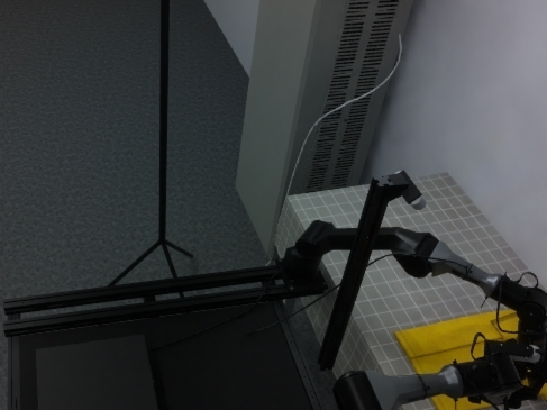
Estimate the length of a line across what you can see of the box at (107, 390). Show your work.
Actual size ≈ 25.9 cm
Edge pixels: (37, 401), (153, 384)
Apparent size = √((153 - 37)² + (401 - 384)²) = 117 px
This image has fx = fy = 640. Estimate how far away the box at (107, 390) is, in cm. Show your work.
Depth = focal length · actual size / apparent size = 640 · 25.9 / 117 = 141.7 cm
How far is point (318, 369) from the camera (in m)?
2.45
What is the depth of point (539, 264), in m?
1.78
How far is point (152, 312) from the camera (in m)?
1.68
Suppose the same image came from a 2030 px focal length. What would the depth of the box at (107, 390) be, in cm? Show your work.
Depth = focal length · actual size / apparent size = 2030 · 25.9 / 117 = 449.4 cm
